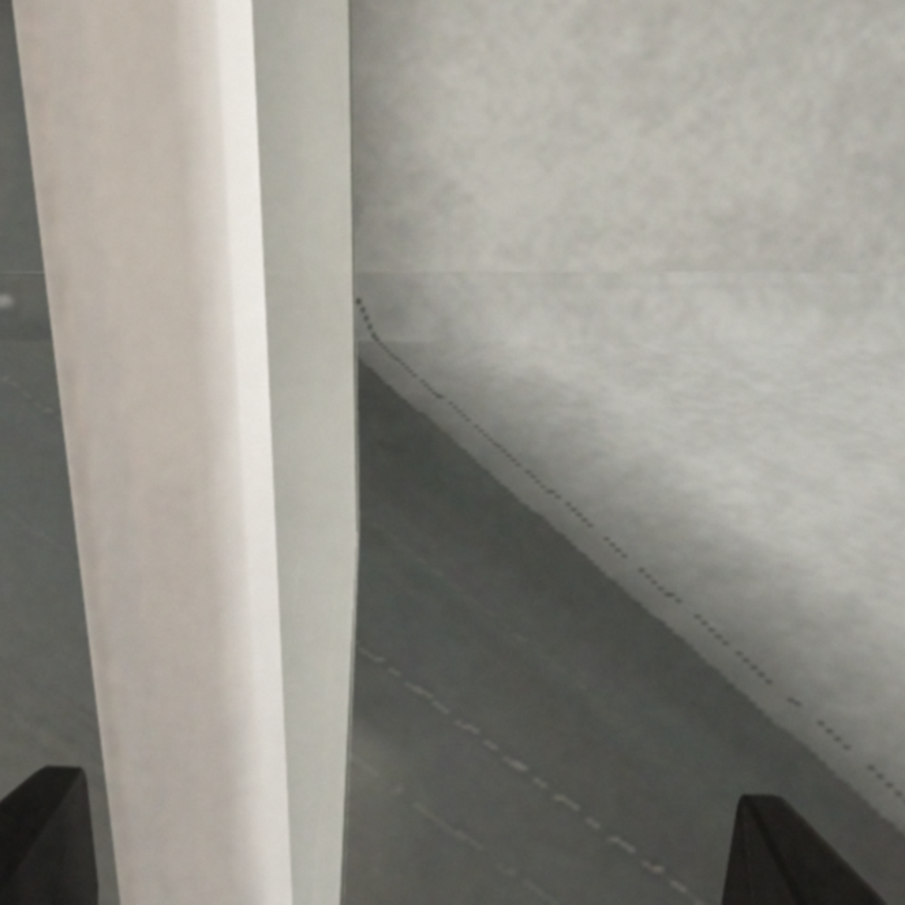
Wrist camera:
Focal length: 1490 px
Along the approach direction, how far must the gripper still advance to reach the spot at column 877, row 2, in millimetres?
367 millimetres
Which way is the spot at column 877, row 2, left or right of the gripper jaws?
right
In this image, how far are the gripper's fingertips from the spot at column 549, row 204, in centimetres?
37.6 centimetres
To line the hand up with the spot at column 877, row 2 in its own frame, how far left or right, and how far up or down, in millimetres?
125 millimetres right, 26 millimetres down
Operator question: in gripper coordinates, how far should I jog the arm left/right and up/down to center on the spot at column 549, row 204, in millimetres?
31 millimetres right, 89 millimetres down
